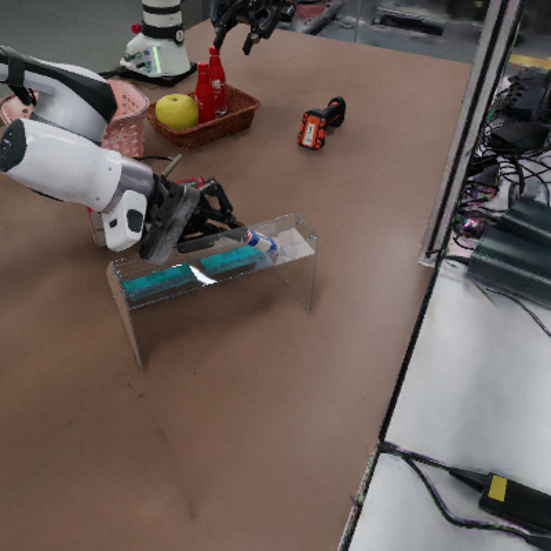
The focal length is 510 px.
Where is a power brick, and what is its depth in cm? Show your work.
Pixel: (535, 503)
Edge pixels: (500, 512), (511, 480)
Size in the image = sqrt((511 - 500)^2 + (512 - 480)^2) = 34 px
Physical size ≈ 4.4 cm
Distance = focal length * physical size / size in the image = 510 * 4.4 / 34 = 66.0 cm
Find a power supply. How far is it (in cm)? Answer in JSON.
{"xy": [503, 261], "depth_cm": 98.7}
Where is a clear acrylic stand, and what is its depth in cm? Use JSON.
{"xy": [288, 254], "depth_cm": 79.8}
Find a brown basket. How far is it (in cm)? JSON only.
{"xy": [182, 139], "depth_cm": 129.8}
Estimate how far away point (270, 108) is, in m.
1.547
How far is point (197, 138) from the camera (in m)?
1.325
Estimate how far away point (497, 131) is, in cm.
140.5
